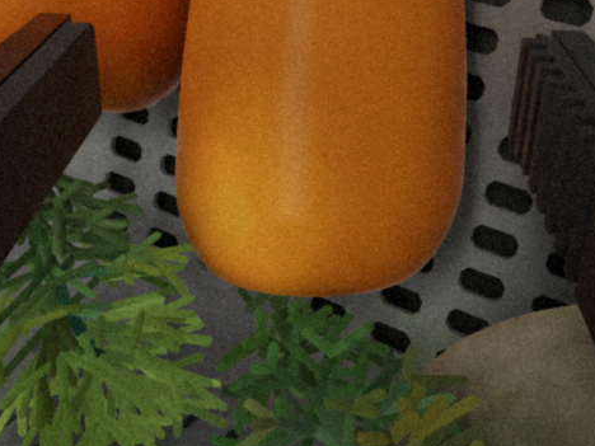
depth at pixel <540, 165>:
8.3 cm
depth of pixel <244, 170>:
10.1 cm
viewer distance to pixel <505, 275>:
13.0 cm
